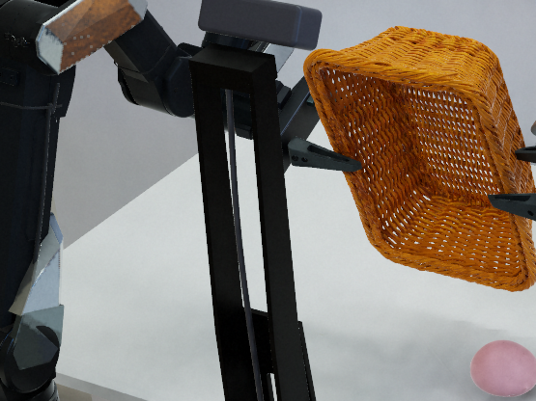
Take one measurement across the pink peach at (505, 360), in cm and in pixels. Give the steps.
Physical span ~ 5.6 cm
Opposite edges: (505, 340), (505, 396)
Span in the image = 396 - 340 = 56 px
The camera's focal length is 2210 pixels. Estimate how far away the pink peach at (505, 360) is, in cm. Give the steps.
Distance from the camera = focal length * physical span / span in the image = 2210 * 5.6 / 56 = 221.0 cm
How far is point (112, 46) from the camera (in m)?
2.114
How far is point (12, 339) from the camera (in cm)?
205.6
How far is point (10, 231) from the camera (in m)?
2.046
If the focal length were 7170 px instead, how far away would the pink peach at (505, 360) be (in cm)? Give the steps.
Distance from the camera = focal length * physical span / span in the image = 7170 * 5.6 / 56 = 717.0 cm
